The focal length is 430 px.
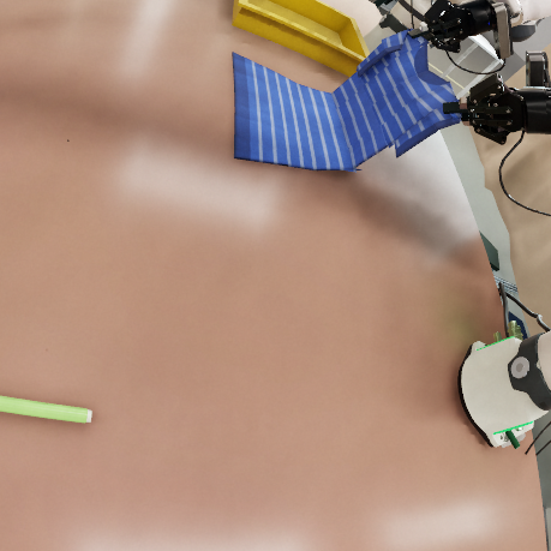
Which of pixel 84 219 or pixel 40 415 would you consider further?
pixel 84 219

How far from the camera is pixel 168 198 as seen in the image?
21.74 inches

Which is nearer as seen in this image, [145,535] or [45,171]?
[145,535]

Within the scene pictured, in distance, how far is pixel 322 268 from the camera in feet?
2.05

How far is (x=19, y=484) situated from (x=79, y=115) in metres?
0.49

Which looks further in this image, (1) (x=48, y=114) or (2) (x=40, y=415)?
(1) (x=48, y=114)

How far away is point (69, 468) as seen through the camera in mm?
339

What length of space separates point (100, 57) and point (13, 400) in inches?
22.70

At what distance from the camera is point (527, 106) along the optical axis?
520 mm

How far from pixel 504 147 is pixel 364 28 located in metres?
0.85

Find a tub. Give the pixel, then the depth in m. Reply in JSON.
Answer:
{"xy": [310, 25], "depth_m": 1.089}

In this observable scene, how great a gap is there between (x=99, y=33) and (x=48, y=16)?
11.3 centimetres

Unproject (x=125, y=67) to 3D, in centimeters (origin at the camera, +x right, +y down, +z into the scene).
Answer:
(-25.3, -36.0, 64.5)

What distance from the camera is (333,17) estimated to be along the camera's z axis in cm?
111.1

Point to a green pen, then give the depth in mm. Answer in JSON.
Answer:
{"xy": [60, 412], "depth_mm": 349}

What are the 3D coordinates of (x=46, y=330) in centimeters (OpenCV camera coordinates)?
(-23.6, 5.1, 39.4)

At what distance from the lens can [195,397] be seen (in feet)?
1.44

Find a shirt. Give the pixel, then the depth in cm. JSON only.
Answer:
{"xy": [309, 129], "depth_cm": 78.7}

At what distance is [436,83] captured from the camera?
2.205 ft

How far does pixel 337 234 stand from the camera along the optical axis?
0.68 metres
